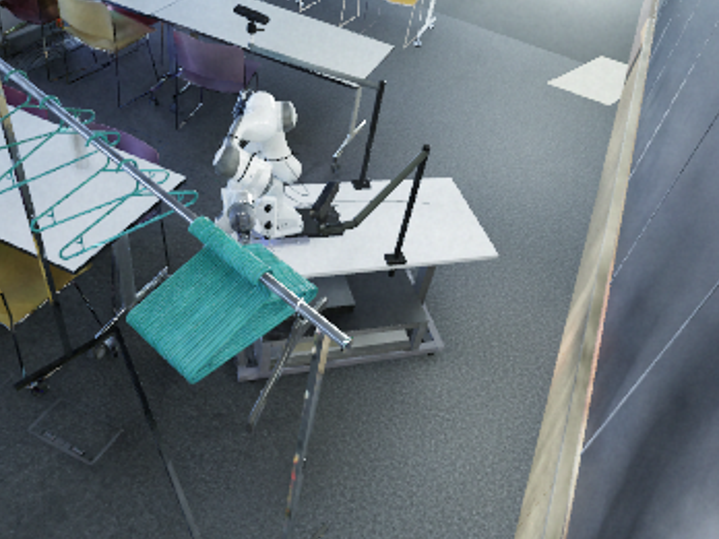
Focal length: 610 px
what depth is the point at 32,500 at
In feet, please. A rough figure will do. Write numbers in words.

eight feet

what depth is the metal clothes rail at 327,329 at
In feet, please. A rough figure will do. Write numbers in words.

four feet

what depth is the point at 168,523 at
In feet, please. A rough figure will do. Write numbers in words.

eight feet

what depth is the point at 443,335 at
In feet, please. A rough figure will do. Write numbers in words.

eleven feet

what depth is the point at 263,186 at
In feet, please. A rough figure will do. Write numbers in words.

six feet

what depth is the point at 220,385 at
In feet, please. A rough figure will do. Write numbers in words.

ten feet

